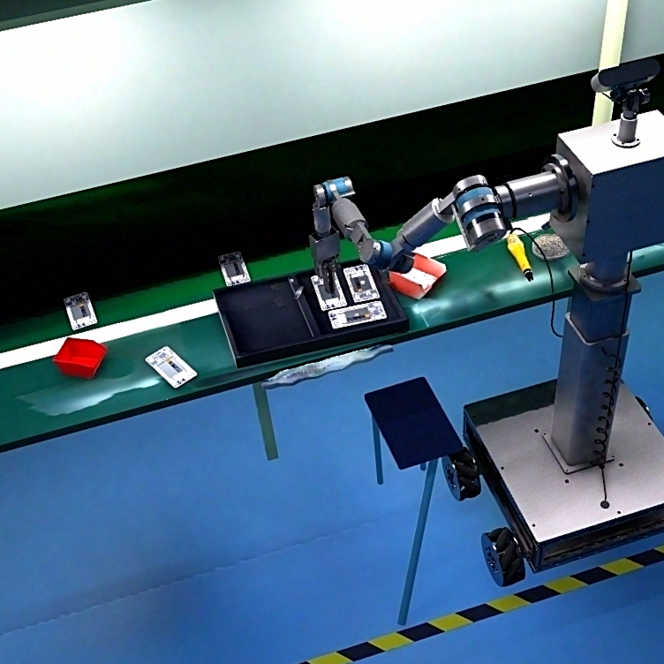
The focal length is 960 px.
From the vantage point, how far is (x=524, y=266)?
3025 millimetres

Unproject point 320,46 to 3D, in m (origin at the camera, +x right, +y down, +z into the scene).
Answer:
(-0.032, -0.755, 2.547)

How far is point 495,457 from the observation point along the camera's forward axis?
3117mm

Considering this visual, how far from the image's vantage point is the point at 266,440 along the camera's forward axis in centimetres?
350.1

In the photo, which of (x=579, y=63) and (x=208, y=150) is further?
(x=579, y=63)

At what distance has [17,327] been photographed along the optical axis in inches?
122.33

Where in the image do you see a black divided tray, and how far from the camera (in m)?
[270, 327], 2.919 m

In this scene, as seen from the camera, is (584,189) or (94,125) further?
(94,125)

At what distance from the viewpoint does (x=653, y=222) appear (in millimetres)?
2386

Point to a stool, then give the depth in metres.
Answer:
(431, 434), 3.026 metres

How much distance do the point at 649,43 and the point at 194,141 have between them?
137.7cm

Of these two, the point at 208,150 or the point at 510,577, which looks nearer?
the point at 208,150

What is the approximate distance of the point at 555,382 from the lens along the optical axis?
332.6 centimetres

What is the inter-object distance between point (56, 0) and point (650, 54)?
1.766 meters

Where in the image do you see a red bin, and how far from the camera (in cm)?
[406,285], 298.2 cm

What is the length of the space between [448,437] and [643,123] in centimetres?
114.1

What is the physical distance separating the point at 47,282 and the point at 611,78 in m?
1.923

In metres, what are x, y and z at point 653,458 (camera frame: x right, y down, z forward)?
(1.024, 0.403, 3.064)

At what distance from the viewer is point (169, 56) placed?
2442 mm

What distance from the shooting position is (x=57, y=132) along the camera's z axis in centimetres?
249.2

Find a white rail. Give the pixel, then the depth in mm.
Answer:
[131, 328], 2994 mm
